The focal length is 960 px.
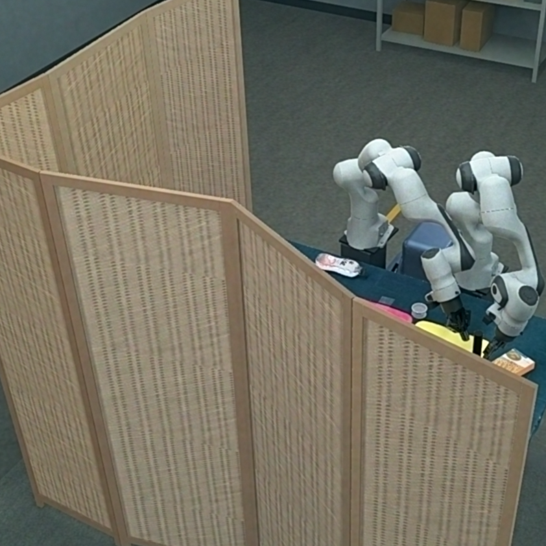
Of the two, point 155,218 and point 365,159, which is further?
point 365,159

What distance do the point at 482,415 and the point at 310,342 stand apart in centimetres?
53.8

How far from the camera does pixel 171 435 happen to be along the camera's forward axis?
323.5cm

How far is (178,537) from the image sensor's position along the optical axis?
3.585 m

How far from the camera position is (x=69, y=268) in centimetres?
289.6

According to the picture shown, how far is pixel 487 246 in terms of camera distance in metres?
3.621

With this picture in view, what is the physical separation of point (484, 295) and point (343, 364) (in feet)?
4.969

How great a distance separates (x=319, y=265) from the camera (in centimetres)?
384.5

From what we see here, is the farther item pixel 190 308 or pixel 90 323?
pixel 90 323

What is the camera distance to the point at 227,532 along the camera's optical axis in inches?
136.42

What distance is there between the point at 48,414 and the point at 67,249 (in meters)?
0.870

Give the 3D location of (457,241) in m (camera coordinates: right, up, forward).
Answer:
(0.653, 0.111, 3.397)

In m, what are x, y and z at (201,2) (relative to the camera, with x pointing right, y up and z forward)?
(-0.286, 1.079, 3.819)

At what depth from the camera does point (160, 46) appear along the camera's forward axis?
373.2 cm

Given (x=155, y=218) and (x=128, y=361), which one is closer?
(x=155, y=218)

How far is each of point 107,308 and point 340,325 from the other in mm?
933

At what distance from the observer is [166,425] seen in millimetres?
3210
